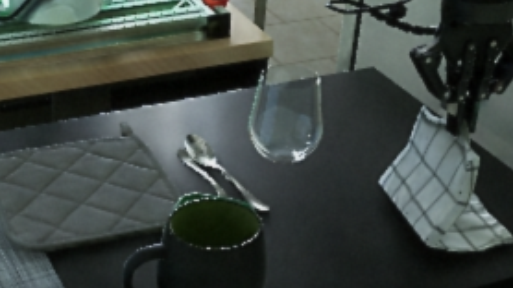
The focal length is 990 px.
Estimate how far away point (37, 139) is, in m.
1.25
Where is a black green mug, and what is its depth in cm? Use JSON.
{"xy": [198, 255], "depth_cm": 88.2}
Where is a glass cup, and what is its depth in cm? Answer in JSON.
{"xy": [286, 108], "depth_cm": 115.8}
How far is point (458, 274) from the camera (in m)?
1.05
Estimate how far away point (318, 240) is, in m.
1.09
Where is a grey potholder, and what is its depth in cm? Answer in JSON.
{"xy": [47, 189], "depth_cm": 113.6}
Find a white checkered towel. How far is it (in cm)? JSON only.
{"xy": [436, 172], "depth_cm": 109.4}
